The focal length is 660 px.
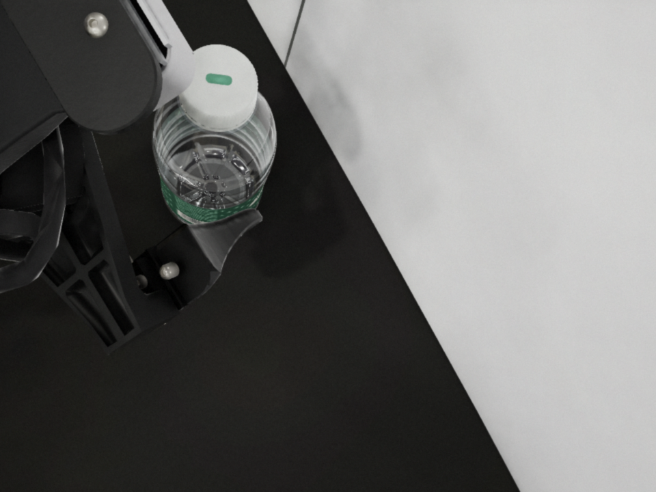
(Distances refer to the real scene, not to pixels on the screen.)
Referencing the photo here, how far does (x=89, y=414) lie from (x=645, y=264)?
0.315 meters

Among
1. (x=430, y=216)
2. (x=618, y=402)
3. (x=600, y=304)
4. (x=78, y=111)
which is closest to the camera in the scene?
(x=78, y=111)

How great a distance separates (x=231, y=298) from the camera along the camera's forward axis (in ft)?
1.366

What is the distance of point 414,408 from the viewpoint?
427 mm

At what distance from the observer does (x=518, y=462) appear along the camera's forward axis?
1.355 ft

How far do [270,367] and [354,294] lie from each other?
72mm

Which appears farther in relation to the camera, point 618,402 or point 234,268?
point 234,268

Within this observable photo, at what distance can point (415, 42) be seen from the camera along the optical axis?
0.918 ft

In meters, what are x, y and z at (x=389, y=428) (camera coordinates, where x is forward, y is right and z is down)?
(0.422, 0.040, 0.118)

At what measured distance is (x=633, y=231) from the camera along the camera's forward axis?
0.703 feet

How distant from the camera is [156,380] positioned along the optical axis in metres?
0.400

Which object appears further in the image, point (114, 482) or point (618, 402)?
point (114, 482)

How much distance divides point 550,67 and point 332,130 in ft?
0.744

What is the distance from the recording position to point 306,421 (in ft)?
1.354

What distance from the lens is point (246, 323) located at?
0.416 m

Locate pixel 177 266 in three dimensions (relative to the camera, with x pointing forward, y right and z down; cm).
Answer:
(22.2, -5.1, 0.7)

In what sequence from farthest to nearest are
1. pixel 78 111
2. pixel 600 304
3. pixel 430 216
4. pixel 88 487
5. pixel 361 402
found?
pixel 361 402, pixel 88 487, pixel 430 216, pixel 600 304, pixel 78 111

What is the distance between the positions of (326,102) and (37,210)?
0.242 metres

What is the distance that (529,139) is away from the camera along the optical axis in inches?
9.47

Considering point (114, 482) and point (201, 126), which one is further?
point (114, 482)

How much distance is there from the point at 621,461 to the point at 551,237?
0.379 feet

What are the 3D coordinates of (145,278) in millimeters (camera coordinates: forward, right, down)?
(225, -62, 11)

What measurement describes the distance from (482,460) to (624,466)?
145 mm
